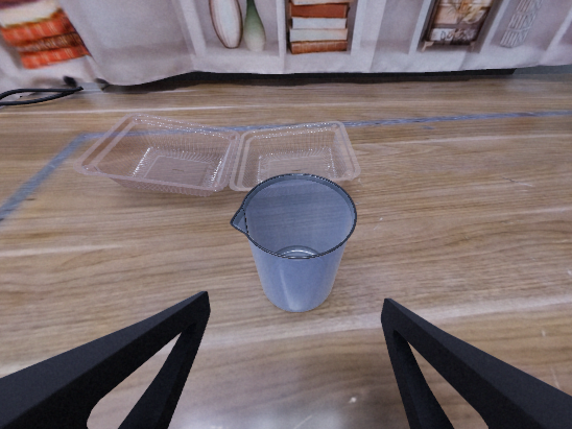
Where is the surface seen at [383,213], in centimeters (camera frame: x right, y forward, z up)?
(12.2, 25.9, 0.0)

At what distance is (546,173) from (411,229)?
264mm

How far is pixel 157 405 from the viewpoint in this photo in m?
0.080

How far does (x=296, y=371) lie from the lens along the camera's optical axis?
156 mm

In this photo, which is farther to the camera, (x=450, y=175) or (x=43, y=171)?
(x=43, y=171)

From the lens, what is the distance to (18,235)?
10.14 inches

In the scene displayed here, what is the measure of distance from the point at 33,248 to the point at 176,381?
26.8 cm

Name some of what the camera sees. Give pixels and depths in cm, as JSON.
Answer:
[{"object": "clear clamshell container", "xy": [134, 148], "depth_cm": 30.9}, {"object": "transparent measuring cup", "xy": [289, 254], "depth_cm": 22.3}]

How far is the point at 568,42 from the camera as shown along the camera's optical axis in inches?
19.86

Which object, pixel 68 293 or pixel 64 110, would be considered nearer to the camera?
pixel 68 293

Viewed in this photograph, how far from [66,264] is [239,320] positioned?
186 mm

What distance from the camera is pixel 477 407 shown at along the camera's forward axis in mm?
48

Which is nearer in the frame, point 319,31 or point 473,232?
point 473,232

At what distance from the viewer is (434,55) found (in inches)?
21.07

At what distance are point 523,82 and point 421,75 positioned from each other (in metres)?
0.264

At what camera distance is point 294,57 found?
1.679ft

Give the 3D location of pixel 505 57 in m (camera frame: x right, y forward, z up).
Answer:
(0.578, 0.547, 0.405)

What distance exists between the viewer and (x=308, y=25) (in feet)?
1.582
